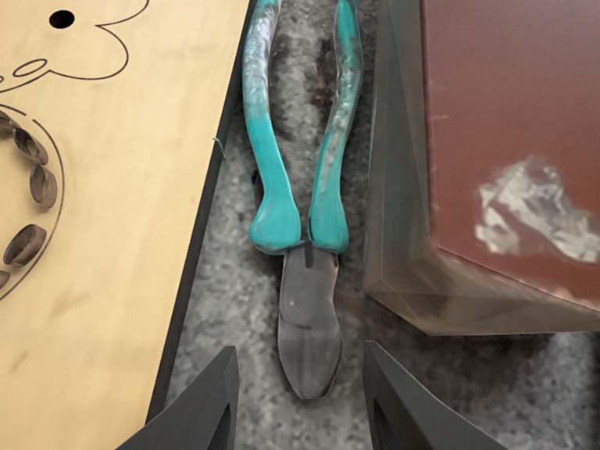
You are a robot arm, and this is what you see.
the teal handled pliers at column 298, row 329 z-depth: 4.7 in
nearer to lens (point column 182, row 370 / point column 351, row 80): point column 182, row 370
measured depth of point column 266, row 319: 5.3 in
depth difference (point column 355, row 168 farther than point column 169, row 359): 1.4 in
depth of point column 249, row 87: 5.7 in
